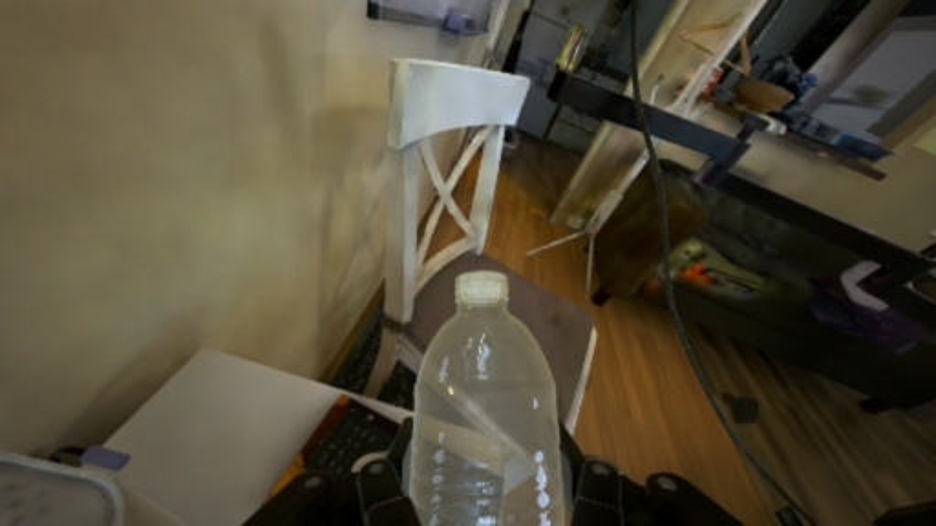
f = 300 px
how far away is the white chair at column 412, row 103 from the camera in this shot
Report lengths in cm. Just the number.
Answer:
37
Quick one: lateral offset from the jaws to the white chair, in cm? Just the number. Positive means right.
Answer:
-8
